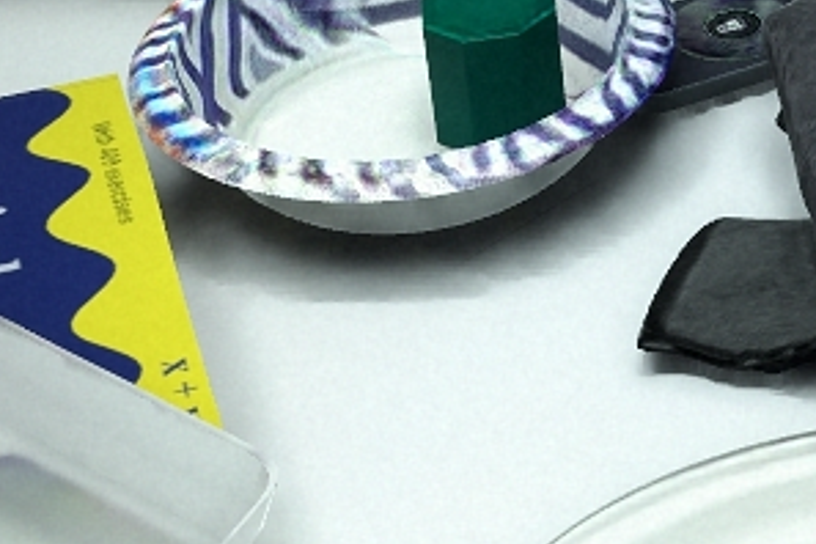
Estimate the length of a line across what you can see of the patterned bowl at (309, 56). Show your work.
Actual size ≈ 15.0 cm
Opposite edges: (129, 72), (664, 72)
Size in the image = 664 - 129 = 535 px
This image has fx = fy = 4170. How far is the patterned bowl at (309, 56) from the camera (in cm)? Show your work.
Distance = focal length * actual size / size in the image = 4170 * 15.0 / 535 = 116.9 cm
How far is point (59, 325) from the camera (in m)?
1.04
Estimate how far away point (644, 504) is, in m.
1.02
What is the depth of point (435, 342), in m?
1.11
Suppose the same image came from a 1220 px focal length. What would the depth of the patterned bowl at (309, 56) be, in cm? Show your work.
Distance = focal length * actual size / size in the image = 1220 * 15.0 / 535 = 34.2 cm
